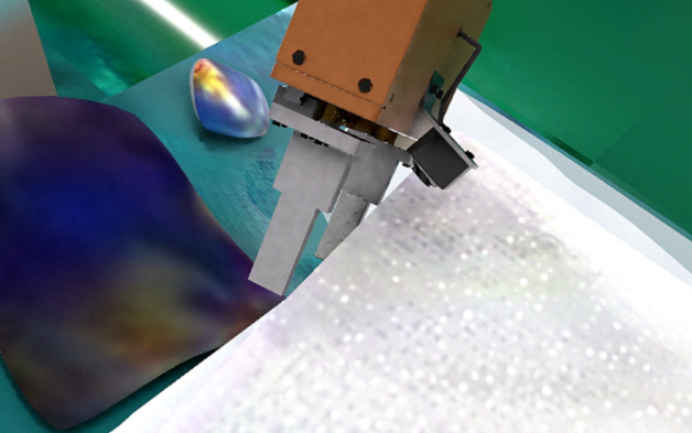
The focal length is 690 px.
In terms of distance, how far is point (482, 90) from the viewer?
6.462 ft

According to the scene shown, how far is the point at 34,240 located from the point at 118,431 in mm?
303

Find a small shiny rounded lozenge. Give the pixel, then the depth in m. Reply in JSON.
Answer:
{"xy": [222, 98], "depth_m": 0.736}

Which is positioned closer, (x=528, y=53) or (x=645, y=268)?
(x=645, y=268)

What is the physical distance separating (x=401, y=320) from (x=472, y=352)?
35mm

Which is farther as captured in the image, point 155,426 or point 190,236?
point 190,236

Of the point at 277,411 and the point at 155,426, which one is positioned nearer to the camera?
the point at 277,411

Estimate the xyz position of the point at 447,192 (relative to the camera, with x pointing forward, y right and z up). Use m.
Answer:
(0.369, 0.054, 0.013)

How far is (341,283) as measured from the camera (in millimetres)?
325

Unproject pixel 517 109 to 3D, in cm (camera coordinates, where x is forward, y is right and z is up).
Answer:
(193.7, 47.9, 29.9)

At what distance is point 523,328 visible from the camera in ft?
1.08

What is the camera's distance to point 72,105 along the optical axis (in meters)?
0.62

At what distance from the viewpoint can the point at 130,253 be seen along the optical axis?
591 millimetres

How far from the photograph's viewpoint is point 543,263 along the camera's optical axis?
13.94 inches

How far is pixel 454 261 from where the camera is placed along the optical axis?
0.34 meters

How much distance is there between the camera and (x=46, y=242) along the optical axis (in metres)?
0.57

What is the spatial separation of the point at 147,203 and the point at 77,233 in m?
0.06

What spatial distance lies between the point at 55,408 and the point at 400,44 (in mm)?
432
